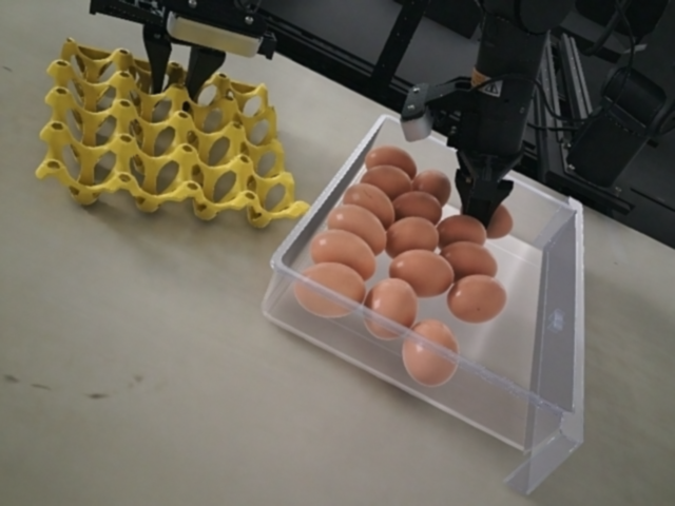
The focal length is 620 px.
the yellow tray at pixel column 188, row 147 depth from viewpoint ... 51.2 cm
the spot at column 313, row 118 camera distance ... 73.8 cm
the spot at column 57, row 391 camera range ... 36.7 cm
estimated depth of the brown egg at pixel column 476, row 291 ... 52.0 cm
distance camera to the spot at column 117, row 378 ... 38.8 cm
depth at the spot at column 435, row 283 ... 52.3 cm
